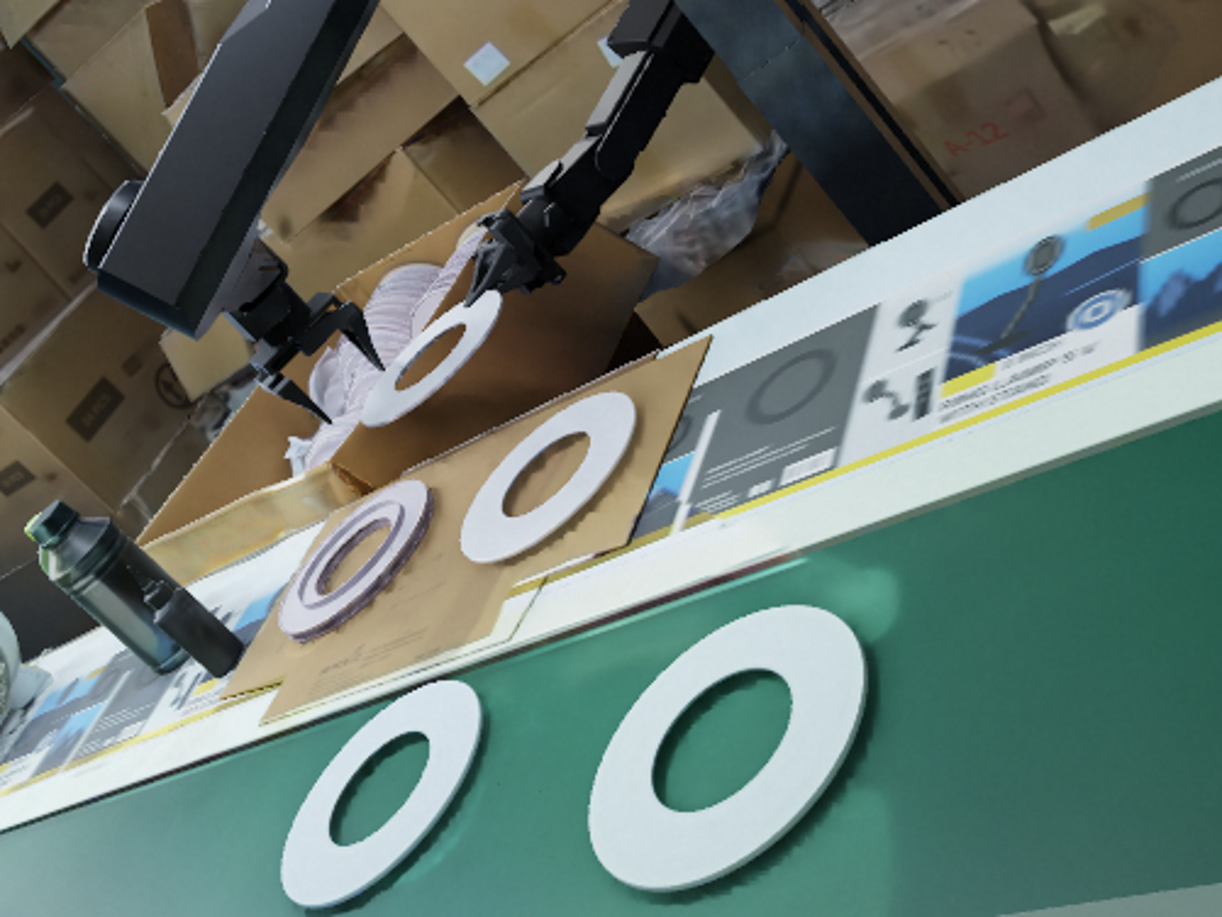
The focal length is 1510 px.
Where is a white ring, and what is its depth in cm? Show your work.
Location: (835, 652)
Edge pixels: (607, 870), (850, 627)
Apparent size = √((850 - 607)² + (870 - 627)²) = 344 px
Actual size ≈ 19.6 cm
Distance from the camera = focal length · actual size / apparent size = 1510 · 19.6 / 344 = 86.0 cm
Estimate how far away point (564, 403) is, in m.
1.441
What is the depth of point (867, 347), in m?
1.116
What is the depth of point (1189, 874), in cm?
61.0
